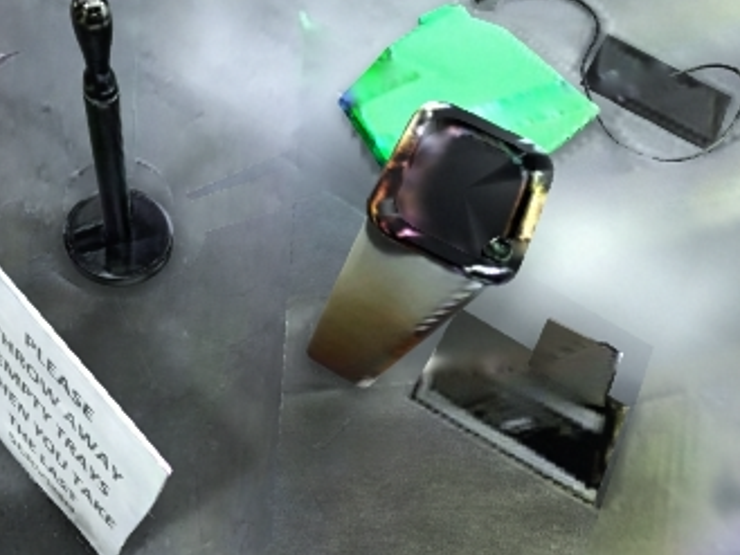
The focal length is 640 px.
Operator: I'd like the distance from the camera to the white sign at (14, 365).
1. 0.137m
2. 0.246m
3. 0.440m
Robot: 3. 0.440m
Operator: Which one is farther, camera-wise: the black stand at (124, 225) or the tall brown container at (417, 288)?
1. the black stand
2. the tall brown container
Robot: 1. the black stand
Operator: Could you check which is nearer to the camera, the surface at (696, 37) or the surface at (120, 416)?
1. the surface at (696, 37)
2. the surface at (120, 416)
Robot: 2. the surface at (120, 416)
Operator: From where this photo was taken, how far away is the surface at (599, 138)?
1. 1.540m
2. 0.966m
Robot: 2. 0.966m
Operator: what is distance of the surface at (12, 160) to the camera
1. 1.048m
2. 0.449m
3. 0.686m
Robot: 3. 0.686m
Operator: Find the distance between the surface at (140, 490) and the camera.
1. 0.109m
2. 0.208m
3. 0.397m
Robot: 3. 0.397m
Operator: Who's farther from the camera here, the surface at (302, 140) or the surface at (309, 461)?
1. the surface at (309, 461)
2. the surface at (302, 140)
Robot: 2. the surface at (302, 140)
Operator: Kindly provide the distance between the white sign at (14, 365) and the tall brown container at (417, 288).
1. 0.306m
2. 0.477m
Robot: 1. 0.306m
